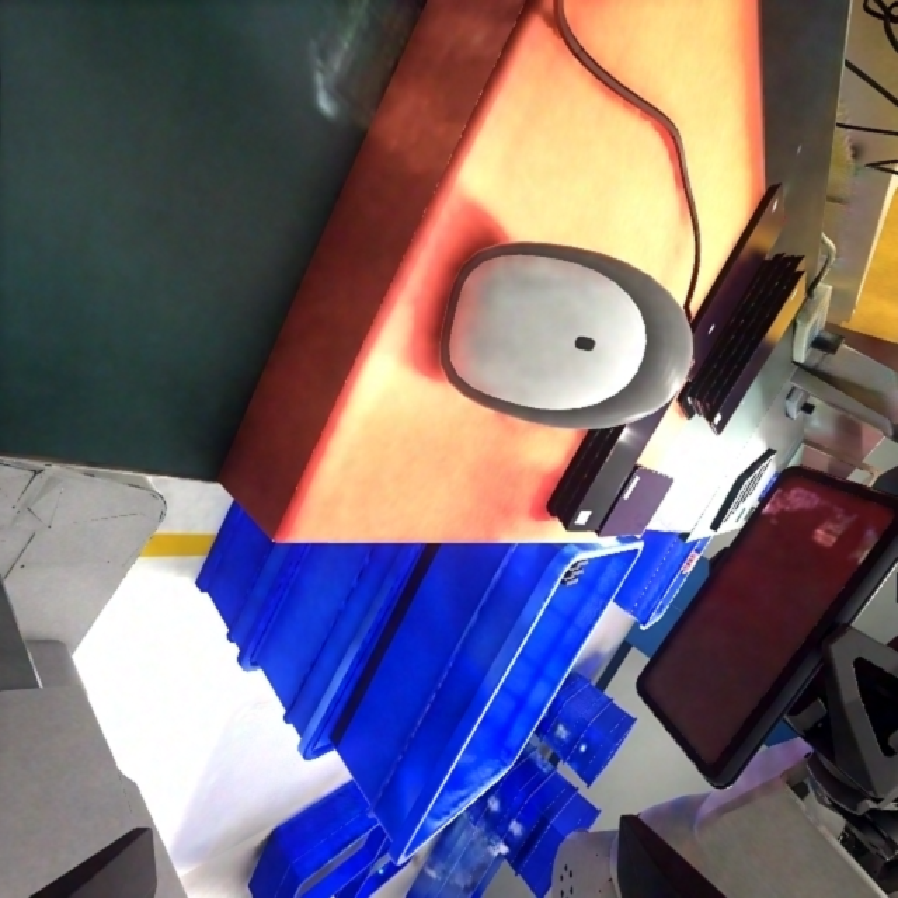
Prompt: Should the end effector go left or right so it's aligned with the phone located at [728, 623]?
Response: right

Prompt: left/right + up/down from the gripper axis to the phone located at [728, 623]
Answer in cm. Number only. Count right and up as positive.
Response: [+16.5, -4.4]

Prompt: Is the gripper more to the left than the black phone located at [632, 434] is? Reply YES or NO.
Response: YES

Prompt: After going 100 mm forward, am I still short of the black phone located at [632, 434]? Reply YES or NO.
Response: YES

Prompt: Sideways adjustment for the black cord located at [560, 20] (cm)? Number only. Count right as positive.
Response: +5.1

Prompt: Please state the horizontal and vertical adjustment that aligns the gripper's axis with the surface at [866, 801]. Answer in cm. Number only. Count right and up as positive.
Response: [+26.3, -16.4]

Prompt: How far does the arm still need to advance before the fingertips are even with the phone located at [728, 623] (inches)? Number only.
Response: 7.0

